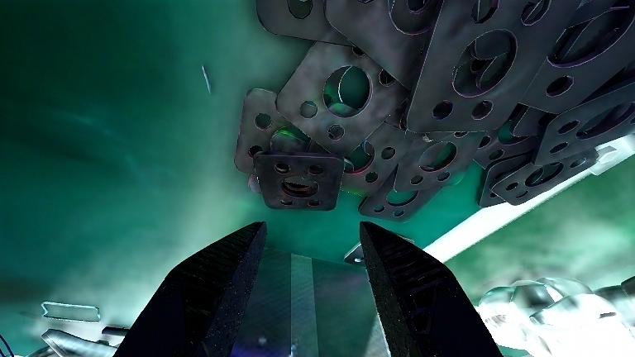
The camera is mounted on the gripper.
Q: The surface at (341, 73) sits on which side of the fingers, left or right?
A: My answer: right.
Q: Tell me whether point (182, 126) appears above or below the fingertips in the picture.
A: Point (182, 126) appears above the fingertips in the picture.
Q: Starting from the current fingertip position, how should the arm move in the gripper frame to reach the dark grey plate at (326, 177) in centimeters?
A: You'd move 0.8cm right, 2.9cm up and 0.5cm forward.
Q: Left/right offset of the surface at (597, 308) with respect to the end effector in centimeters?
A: Estimate: 33.3cm right.
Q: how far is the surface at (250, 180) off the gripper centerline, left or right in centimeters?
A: Should be 4.2cm left.
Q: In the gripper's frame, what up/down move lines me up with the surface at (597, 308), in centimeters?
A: Move 16.6cm down.
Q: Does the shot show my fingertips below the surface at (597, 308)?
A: No.
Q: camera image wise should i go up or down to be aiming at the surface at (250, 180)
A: Nudge it up.
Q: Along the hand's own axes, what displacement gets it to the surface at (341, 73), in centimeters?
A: It's 1.4cm right, 8.4cm up and 0.7cm forward in the gripper's frame.
